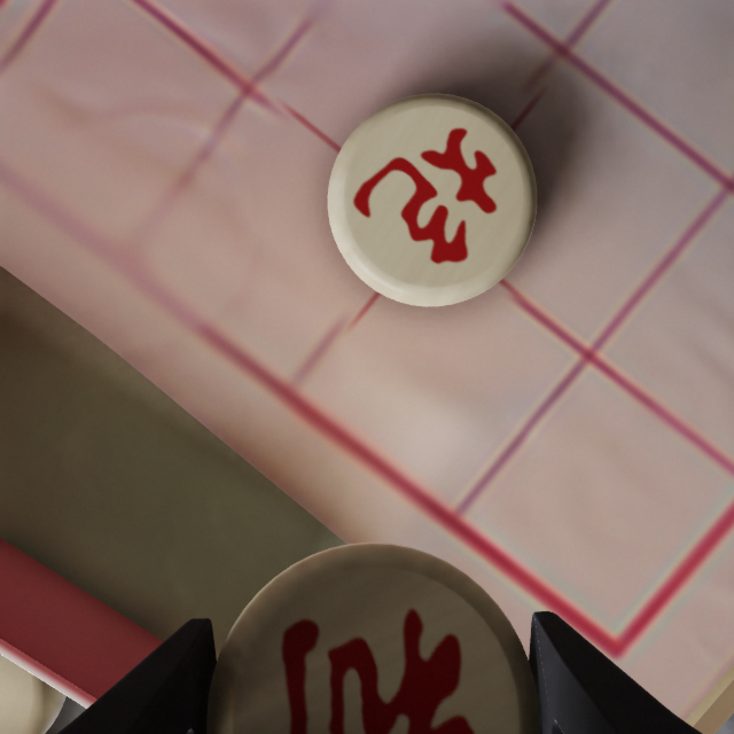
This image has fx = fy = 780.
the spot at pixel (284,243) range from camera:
7.2 in
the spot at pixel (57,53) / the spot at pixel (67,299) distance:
2.3 in
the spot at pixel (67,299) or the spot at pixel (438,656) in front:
the spot at pixel (438,656)
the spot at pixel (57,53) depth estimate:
7.2 in
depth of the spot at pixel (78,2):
7.1 in
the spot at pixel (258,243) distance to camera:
7.2 in
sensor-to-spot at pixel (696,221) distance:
7.1 in
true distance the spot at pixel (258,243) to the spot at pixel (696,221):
4.0 in
